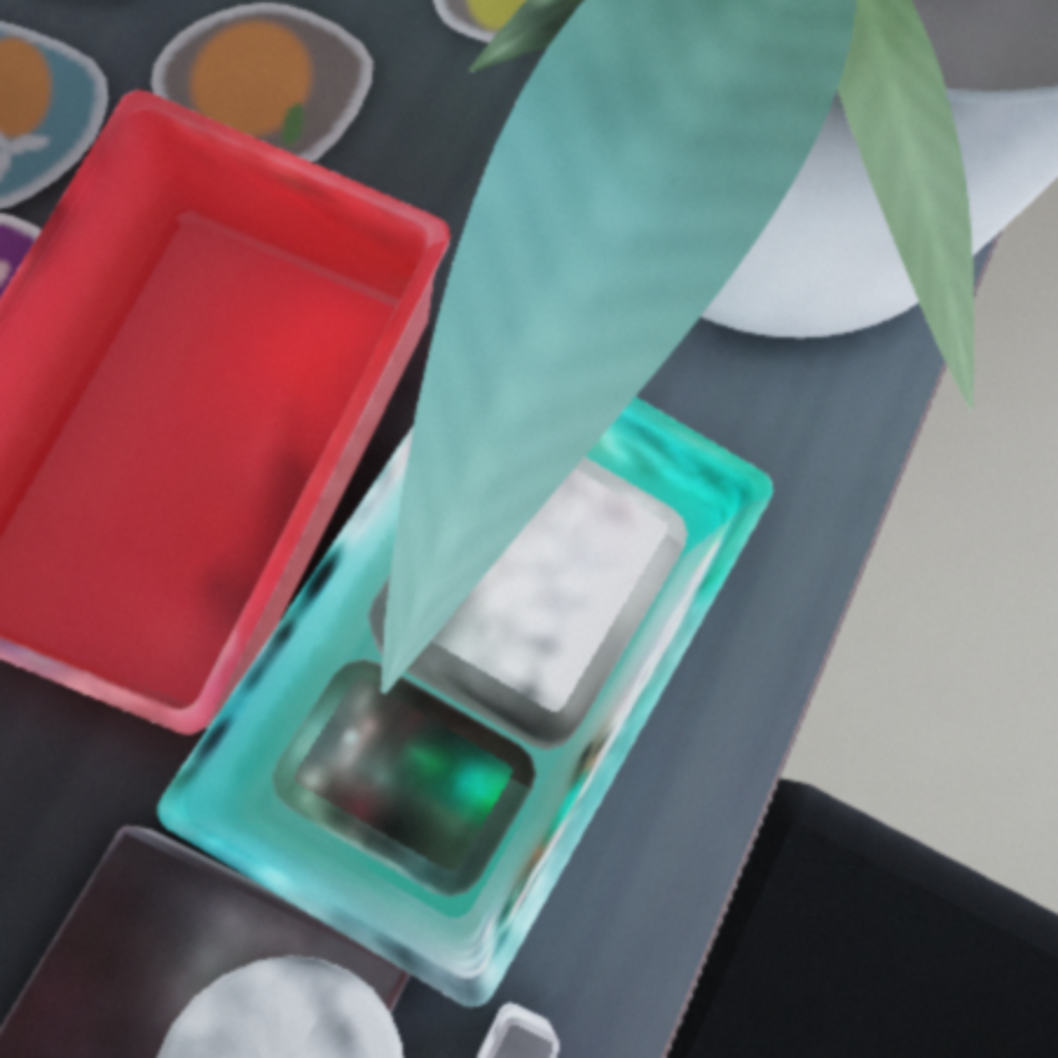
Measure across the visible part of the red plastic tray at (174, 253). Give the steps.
Physical size ≈ 14.7 cm
Edge pixels: (29, 671), (288, 152)
Size in pixels = √((288 − 29)² + (671 − 152)²) = 580 px
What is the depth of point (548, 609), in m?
0.360
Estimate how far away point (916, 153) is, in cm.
27.0
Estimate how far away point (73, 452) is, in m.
0.391
